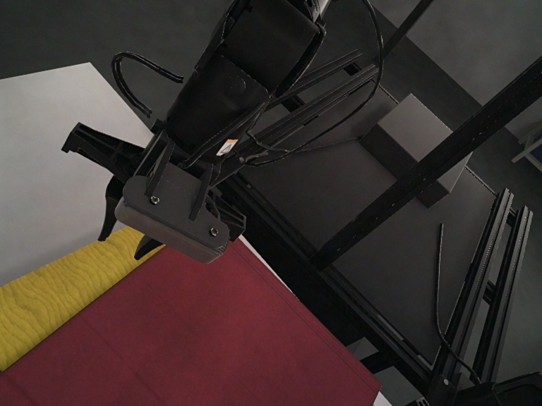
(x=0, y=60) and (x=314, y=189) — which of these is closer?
(x=314, y=189)

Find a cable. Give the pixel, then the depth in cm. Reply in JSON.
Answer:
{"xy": [470, 369], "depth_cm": 71.2}

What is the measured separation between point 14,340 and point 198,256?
8.58 inches

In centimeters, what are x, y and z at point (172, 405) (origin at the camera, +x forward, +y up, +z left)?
(41.9, -19.7, 9.6)

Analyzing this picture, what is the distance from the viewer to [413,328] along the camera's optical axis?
778 mm

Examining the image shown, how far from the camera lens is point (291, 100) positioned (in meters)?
1.02

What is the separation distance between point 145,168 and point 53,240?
11.38 inches

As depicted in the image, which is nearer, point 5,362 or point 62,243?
point 5,362

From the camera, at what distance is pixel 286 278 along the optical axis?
3.412ft

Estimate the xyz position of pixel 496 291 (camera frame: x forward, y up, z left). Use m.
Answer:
(0.959, -0.197, -0.502)

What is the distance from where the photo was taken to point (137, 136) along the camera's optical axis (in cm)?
70.2

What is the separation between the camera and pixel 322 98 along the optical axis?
1027 mm

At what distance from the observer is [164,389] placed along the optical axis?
42.3 centimetres

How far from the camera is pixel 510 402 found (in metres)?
0.55

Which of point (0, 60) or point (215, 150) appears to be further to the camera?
point (0, 60)

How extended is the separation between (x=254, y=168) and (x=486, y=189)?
76.2 centimetres

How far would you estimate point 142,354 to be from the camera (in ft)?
1.42

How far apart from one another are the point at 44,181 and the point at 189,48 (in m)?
1.76
